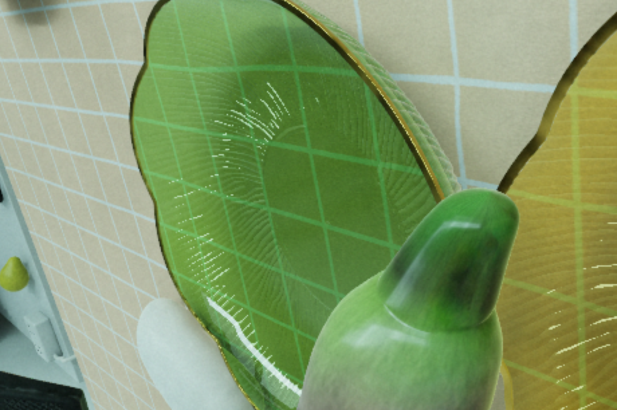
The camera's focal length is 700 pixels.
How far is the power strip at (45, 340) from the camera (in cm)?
105.7
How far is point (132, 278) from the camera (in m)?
0.610
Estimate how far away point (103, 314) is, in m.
0.718
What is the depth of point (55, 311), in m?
1.031
